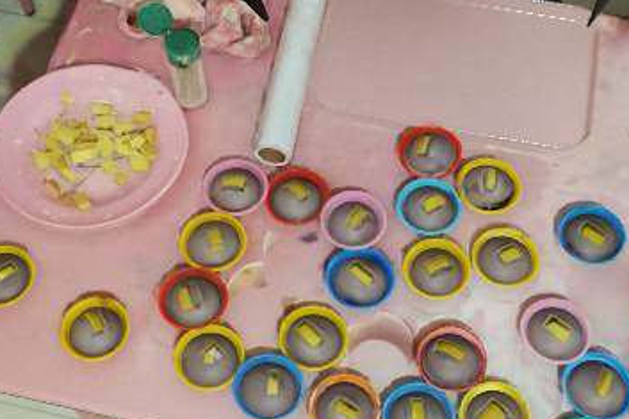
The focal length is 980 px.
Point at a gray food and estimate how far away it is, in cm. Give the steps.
Pixel: (350, 216)
Opposite edges: (327, 223), (379, 223)
Span in pixels = 379 − 327 = 52 px
True span ≈ 6.0 cm
Depth = focal length × true span ÷ span in pixels = 980 × 6.0 ÷ 52 = 113.1 cm
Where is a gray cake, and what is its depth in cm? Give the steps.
Pixel: (430, 156)
Opposite edges: (402, 154), (455, 154)
Span in pixels = 455 − 402 = 53 px
True span ≈ 6.3 cm
Depth = focal length × true span ÷ span in pixels = 980 × 6.3 ÷ 53 = 116.5 cm
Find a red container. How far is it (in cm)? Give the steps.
Pixel: (189, 311)
Opposite edges: (156, 298), (227, 298)
Span in pixels = 227 − 156 = 71 px
True span ≈ 7.9 cm
Depth = focal length × true span ÷ span in pixels = 980 × 7.9 ÷ 71 = 109.0 cm
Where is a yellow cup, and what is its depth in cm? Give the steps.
Pixel: (200, 350)
Opposite edges: (174, 357), (244, 357)
Span in pixels = 244 − 174 = 70 px
True span ≈ 7.6 cm
Depth = focal length × true span ÷ span in pixels = 980 × 7.6 ÷ 70 = 106.4 cm
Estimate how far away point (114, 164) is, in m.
1.202
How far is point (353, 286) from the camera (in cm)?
110.4
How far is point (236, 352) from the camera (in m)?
1.076
